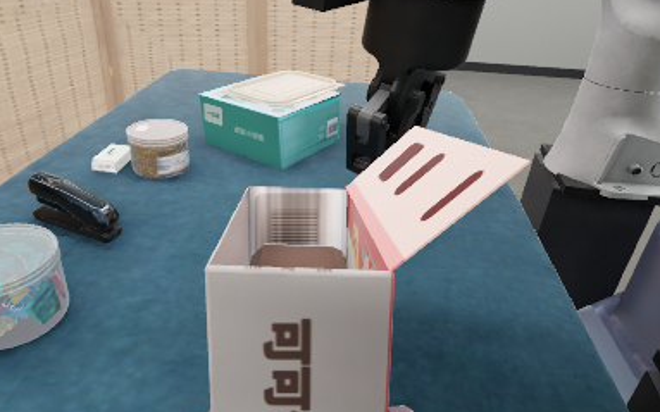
From the camera's point of view, which is nearer: the snack box at pixel (300,378) or the clear jar at pixel (142,159)?
snack box

What depth does the camera see the black stapler at pixel (73,202) at? Give it in mm.
526

Which has the lower depth value, the spot at (407,106) or the spot at (324,285)?
spot at (324,285)

The black stapler at pixel (73,202) is how far from the clear jar at pixel (142,159)? Give it in mm.
159

